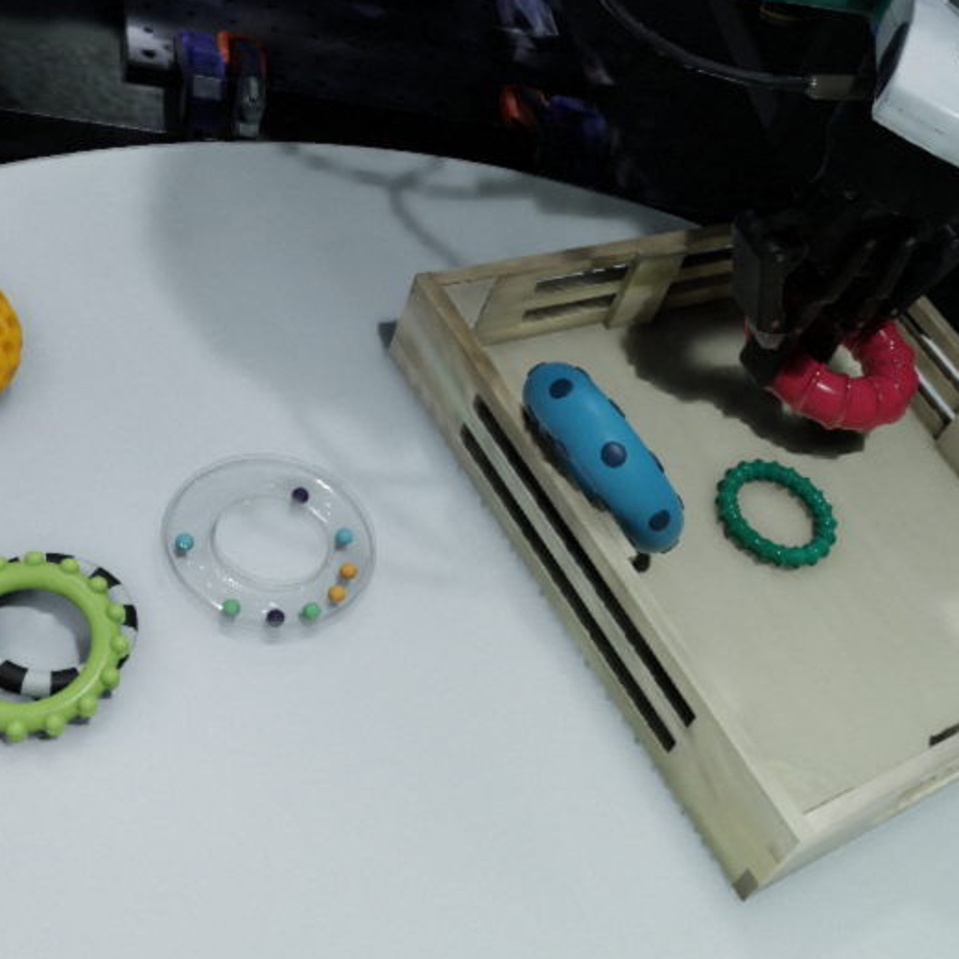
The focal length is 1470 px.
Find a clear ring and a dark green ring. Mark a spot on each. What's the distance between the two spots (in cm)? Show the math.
Clear ring: at (319, 506), depth: about 59.6 cm
Dark green ring: at (766, 546), depth: about 68.9 cm
Gap in the image plane: about 18.7 cm
Depth gap = 68.9 - 59.6 = 9.3 cm
Total distance = sqrt(gap in the image plane^2 + depth gap^2) = sqrt(18.7^2 + 9.3^2) = 20.9 cm
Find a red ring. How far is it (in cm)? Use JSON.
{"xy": [875, 342], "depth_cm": 75.7}
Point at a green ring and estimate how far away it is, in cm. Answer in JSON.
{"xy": [87, 602], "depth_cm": 52.4}
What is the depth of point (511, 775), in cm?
57.5
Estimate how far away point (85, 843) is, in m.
0.495
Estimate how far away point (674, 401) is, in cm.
74.6
